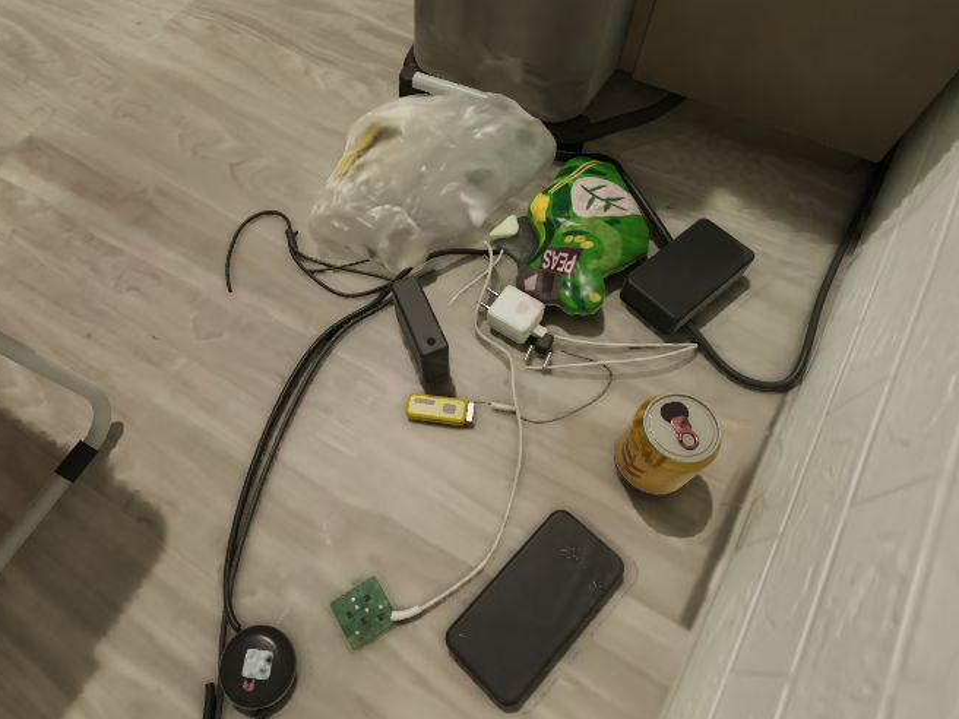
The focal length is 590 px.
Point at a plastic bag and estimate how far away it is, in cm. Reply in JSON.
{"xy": [411, 202], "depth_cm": 61.1}
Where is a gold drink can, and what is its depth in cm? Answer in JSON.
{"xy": [677, 442], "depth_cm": 44.6}
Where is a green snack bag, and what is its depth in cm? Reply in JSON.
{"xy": [573, 217], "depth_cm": 61.3}
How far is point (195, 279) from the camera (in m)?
0.65
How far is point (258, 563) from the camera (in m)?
0.51
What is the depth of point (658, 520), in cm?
50.5
